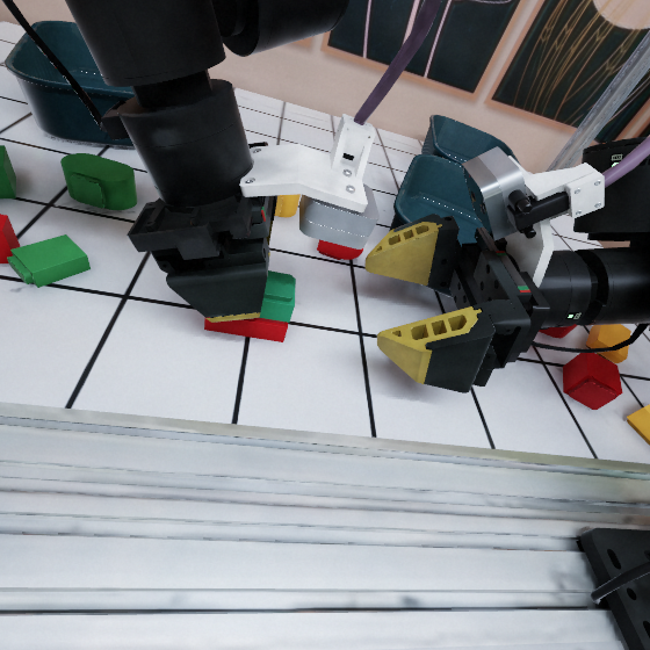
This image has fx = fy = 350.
The depth gap between the surface at column 309, row 623 and the farther green round toy brick at column 112, row 190 is 0.145 meters.
The surface at column 363, row 495 and the red toy brick at column 604, row 383 differ in depth, and the closer of them is the surface at column 363, row 495.
The picture puts the surface at column 55, row 543 at a depth of 0.176 meters.
Of the two, the surface at column 223, row 348 and the surface at column 586, row 78, the one nearest the camera is the surface at column 223, row 348.
Seen from the camera, the surface at column 202, row 606 lies at a depth of 0.184 meters.
The surface at column 167, row 164 appears at a camera distance of 0.169 meters.
